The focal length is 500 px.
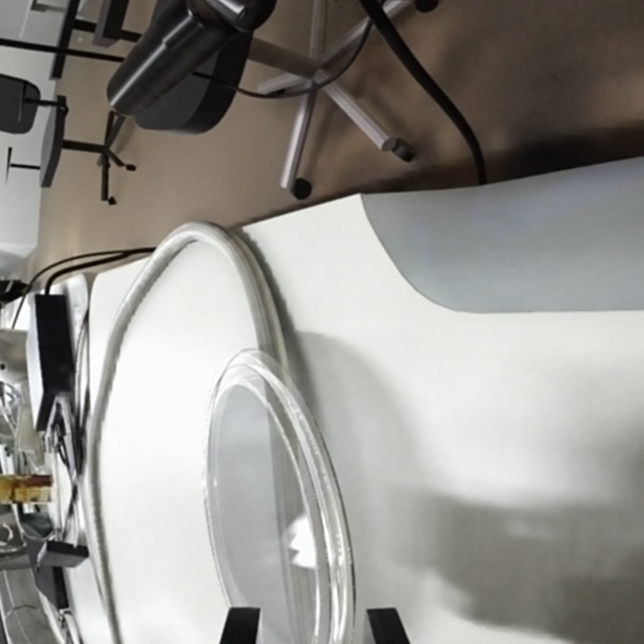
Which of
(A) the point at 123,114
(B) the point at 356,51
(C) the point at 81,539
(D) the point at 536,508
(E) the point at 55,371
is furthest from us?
(C) the point at 81,539

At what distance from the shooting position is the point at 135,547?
1.006 feet

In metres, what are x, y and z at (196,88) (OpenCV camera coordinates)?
(-0.217, -0.411, 0.786)

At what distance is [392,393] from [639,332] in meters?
0.067

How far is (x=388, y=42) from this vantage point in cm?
17.2

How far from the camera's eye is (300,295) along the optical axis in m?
0.161

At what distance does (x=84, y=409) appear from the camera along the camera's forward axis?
0.389 meters

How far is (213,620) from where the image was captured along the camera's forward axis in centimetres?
21.5

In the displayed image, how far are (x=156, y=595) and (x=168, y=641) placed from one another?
0.110 ft

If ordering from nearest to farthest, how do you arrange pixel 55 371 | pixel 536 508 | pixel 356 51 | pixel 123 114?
pixel 536 508 < pixel 123 114 < pixel 356 51 < pixel 55 371

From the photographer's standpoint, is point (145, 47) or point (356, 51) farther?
point (356, 51)

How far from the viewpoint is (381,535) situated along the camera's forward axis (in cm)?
13.2

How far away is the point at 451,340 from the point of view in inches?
4.54

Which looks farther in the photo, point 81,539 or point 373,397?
point 81,539

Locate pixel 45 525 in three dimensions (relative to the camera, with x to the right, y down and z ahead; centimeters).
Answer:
(-41.5, 31.5, 63.0)

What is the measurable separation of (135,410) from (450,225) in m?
0.236

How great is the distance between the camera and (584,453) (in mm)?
89

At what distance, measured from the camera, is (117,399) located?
32.2cm

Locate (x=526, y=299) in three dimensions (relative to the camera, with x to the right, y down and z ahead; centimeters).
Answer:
(4.5, -0.5, 10.2)

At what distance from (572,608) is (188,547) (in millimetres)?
200

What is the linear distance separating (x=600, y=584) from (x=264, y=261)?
0.476 feet

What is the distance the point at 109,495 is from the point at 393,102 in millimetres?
1025

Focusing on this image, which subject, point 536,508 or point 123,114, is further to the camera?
point 123,114
